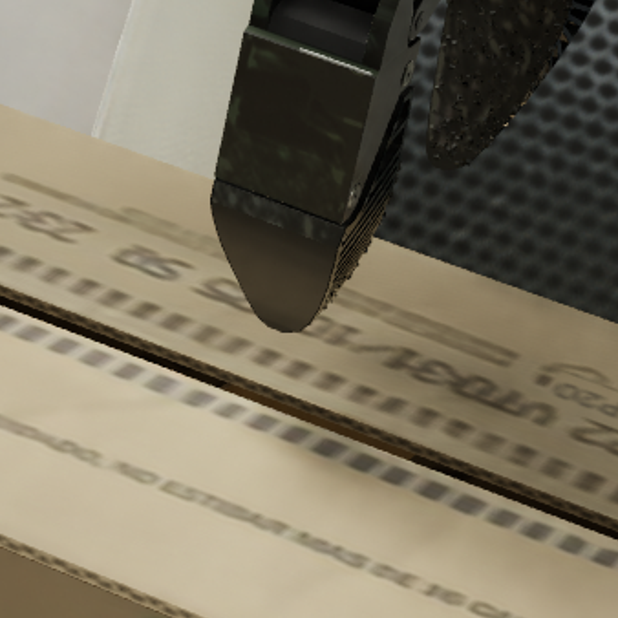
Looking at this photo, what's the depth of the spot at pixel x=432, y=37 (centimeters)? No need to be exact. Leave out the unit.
84
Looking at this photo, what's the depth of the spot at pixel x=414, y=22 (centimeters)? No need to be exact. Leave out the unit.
54
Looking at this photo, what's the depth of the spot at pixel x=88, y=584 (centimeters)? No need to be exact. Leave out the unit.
51
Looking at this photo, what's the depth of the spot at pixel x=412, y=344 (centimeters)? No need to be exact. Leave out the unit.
64
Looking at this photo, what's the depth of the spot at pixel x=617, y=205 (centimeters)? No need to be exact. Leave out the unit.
83
